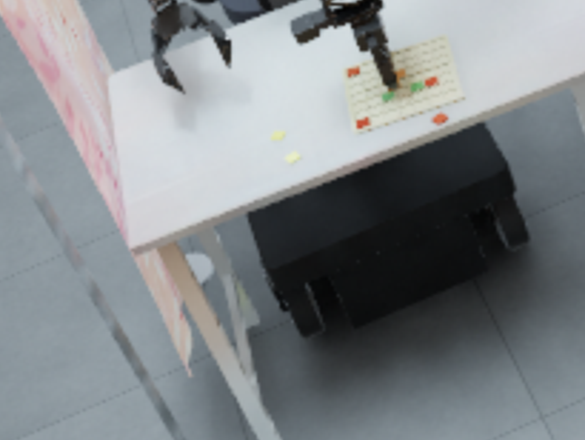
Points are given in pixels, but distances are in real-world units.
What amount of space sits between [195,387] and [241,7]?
3.045 ft

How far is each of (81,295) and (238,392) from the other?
3.131ft

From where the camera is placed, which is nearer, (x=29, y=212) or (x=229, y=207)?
(x=229, y=207)

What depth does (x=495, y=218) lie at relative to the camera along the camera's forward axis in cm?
392.2

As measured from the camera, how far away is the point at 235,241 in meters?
4.36

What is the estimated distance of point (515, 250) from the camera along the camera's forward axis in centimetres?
398.4

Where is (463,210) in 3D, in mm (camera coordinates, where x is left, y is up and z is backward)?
(-375, 21, -3800)

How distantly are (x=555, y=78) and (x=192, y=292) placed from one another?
814 millimetres

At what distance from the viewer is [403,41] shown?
3.43 metres

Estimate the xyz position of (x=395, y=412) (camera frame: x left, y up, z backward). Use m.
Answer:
(-0.220, -0.412, -3.741)

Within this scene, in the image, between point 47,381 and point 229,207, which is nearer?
point 229,207

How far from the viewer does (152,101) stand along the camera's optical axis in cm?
357.4

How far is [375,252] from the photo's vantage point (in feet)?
12.52

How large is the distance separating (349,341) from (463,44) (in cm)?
88.2

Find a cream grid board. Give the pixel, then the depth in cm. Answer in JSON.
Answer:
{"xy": [406, 58], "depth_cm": 337.3}

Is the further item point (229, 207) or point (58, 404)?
point (58, 404)

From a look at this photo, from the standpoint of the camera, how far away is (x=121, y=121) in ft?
11.68

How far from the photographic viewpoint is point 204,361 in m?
4.07
